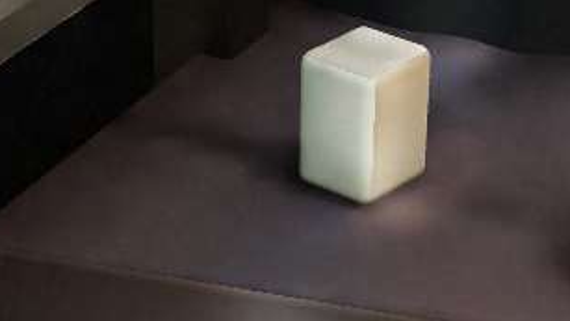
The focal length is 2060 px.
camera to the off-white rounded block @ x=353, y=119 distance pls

962 millimetres

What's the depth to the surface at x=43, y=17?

723 millimetres

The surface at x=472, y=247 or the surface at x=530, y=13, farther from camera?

The surface at x=530, y=13

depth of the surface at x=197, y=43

1136 millimetres

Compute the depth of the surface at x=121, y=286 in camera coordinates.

936 millimetres

